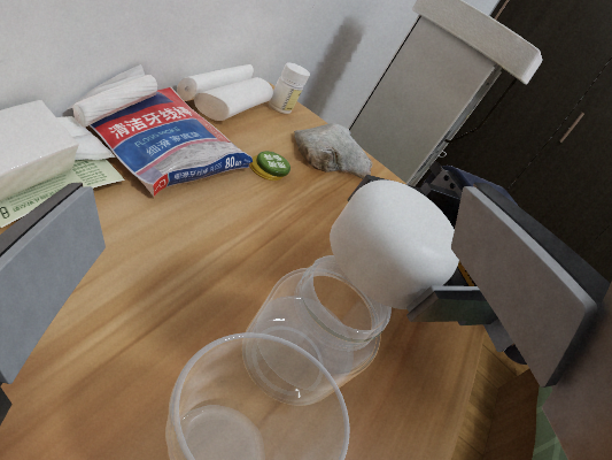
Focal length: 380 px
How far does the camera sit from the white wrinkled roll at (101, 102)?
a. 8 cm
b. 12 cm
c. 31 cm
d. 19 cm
c.
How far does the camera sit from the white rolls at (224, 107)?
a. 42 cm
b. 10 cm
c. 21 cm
a.
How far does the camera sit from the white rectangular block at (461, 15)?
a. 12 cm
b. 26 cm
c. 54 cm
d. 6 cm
c.
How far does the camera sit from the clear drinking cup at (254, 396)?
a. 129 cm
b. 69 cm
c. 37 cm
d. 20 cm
d.
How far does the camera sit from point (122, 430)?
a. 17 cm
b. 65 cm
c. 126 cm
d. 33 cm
a.
